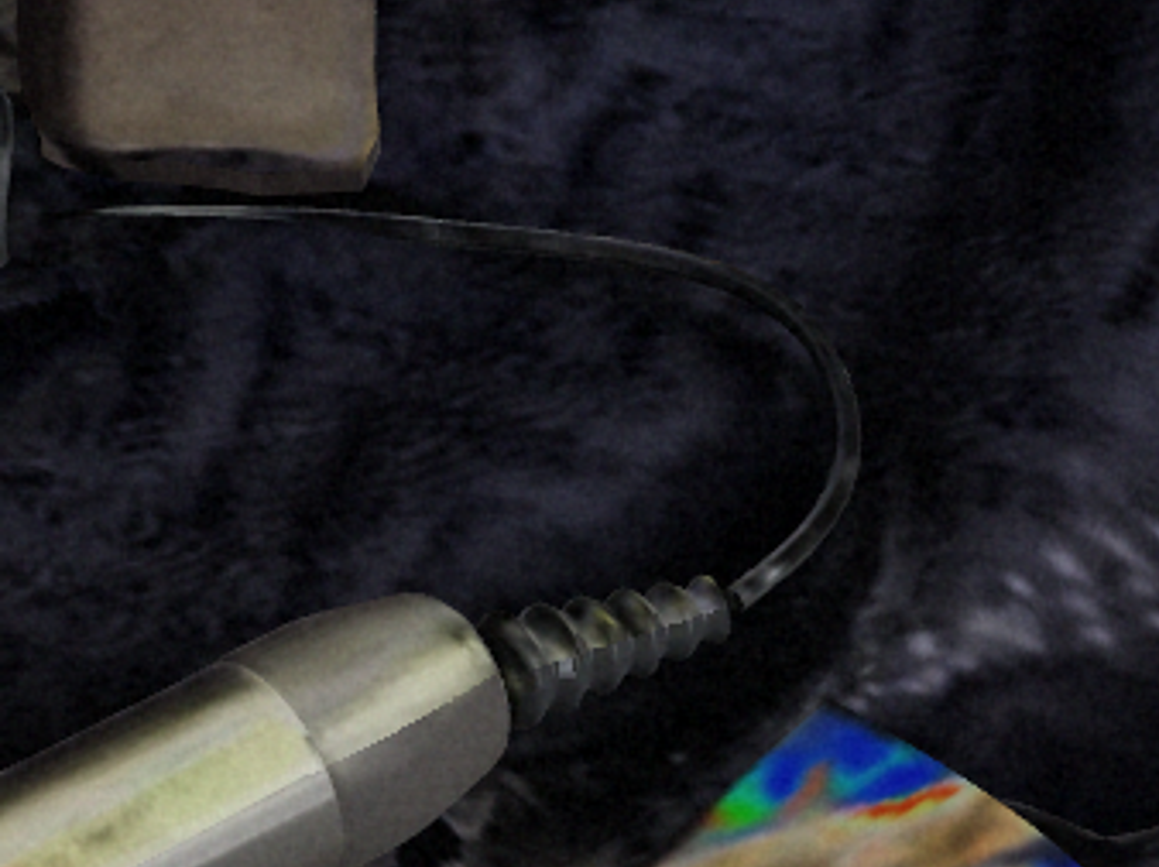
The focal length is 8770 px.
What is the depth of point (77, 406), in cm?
79.5
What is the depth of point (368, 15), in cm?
82.5
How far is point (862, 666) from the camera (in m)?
0.776
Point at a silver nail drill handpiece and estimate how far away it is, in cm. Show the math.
Location: (378, 748)
Edges: (264, 634), (379, 856)
Size in the image = sqrt((379 - 264)^2 + (856 - 634)^2) = 250 px
Actual size: about 2.1 cm
Distance from the camera = focal length * actual size / size in the image = 8770 * 2.1 / 250 = 73.7 cm
